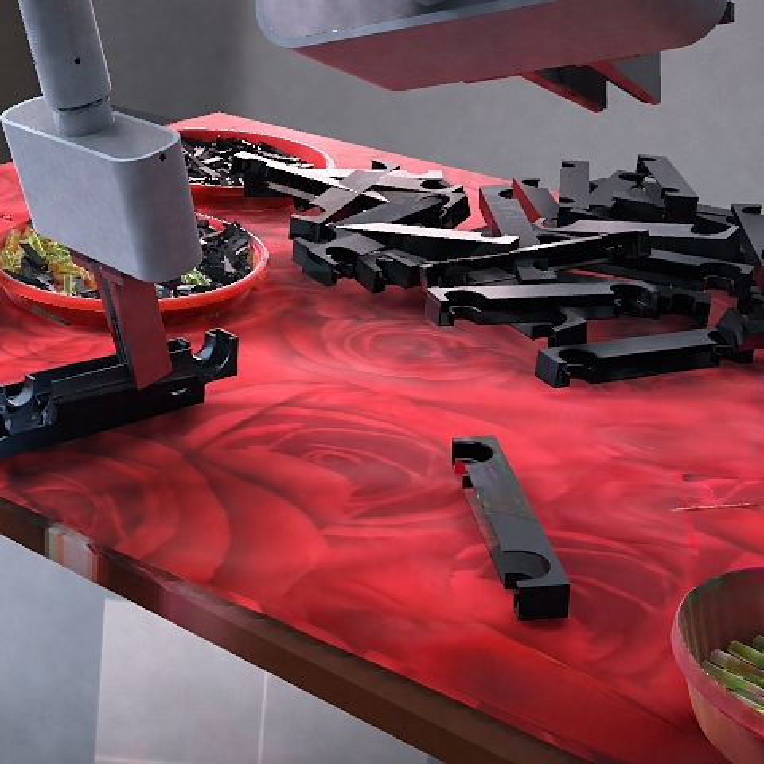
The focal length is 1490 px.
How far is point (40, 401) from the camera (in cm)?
99.6
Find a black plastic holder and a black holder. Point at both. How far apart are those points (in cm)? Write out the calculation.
Black plastic holder: pixel (69, 395), depth: about 98.3 cm
Black holder: pixel (484, 489), depth: about 95.3 cm
Offset in the image plane: about 27.6 cm
Depth offset = 98.3 - 95.3 = 3.0 cm
Total distance = sqrt(offset in the image plane^2 + depth offset^2) = sqrt(27.6^2 + 3.0^2) = 27.8 cm
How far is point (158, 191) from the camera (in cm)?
87.9
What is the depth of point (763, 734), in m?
0.691
